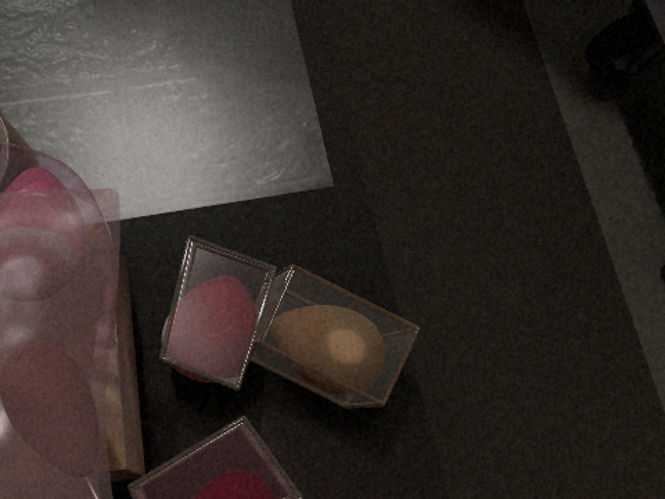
**Question:** What's the 3D distance the clear case located at (209,348) to point (592,150)?
**Answer:** Close to 111.6 cm.

**Question:** Camera-to-clear case located at (209,348) range?
**Answer:** That's 34.5 cm.

**Question:** Can you estimate how far point (510,365) is from point (175,225)?
**Answer:** Straight line: 87.0 cm.

**Question:** What's the length of the vector from point (281,58) to point (520,165)?
**Answer:** Estimated: 91.0 cm.

**Question:** Looking at this photo, what's the depth of point (578,89)?
**Answer:** Somewhere near 135.5 cm.

**Question:** I'm trying to figure out if point (510,365) or point (175,225) is closer to the camera. Which?
**Answer:** It's point (175,225).

**Question:** Which lies at the greater depth: point (592,150) or point (281,58)?
**Answer:** Point (592,150) is more distant.

